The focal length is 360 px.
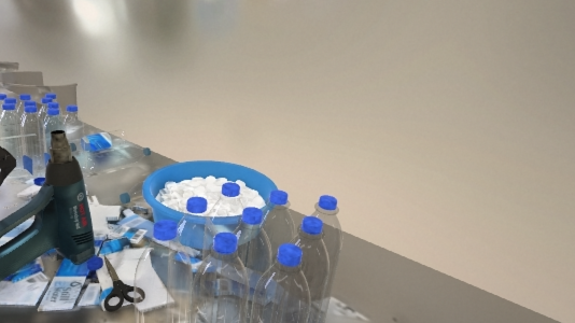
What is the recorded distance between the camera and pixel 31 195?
89.7 cm

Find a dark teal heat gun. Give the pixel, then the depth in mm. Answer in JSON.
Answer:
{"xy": [48, 208], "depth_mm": 626}

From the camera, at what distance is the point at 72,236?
2.182 ft

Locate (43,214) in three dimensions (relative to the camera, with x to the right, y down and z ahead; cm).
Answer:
(-44.0, 9.5, 62.1)

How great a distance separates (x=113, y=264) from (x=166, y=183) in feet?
0.880

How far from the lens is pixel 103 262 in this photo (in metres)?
0.708

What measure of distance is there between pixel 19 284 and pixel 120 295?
0.181 metres

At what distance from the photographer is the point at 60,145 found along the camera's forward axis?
0.614m

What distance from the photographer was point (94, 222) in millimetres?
816

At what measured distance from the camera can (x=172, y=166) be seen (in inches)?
37.80

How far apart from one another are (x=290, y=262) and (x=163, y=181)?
62.1 cm

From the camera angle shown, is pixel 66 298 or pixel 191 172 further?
pixel 191 172

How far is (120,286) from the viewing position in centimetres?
64.6

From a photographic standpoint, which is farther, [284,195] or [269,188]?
[269,188]

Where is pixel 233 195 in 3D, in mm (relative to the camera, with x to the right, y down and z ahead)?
(-88, 52, 548)

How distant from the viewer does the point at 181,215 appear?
0.737 metres

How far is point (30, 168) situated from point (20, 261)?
18.08 inches

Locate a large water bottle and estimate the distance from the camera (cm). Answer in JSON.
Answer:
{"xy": [168, 306], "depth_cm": 43.2}

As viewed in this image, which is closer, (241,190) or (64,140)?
(64,140)
